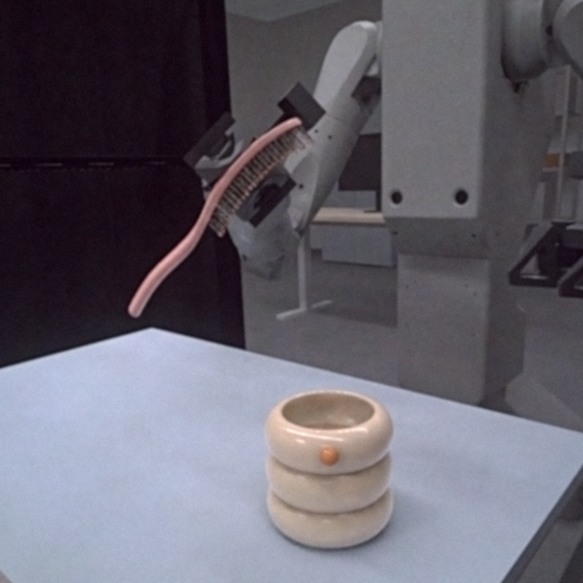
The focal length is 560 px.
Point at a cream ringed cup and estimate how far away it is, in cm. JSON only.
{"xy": [327, 483], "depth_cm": 41.6}
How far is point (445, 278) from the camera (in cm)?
103.6
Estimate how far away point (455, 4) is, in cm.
86.5
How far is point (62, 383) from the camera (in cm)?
82.0
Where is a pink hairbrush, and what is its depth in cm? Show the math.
Location: (169, 263)
Edge pixels: (140, 287), (299, 125)
Span in the image = √((299 - 140)² + (287 - 125)²) = 227 px
Real span ≈ 19.7 cm
Distance = focal length × real span / span in the image = 560 × 19.7 / 227 = 48.6 cm
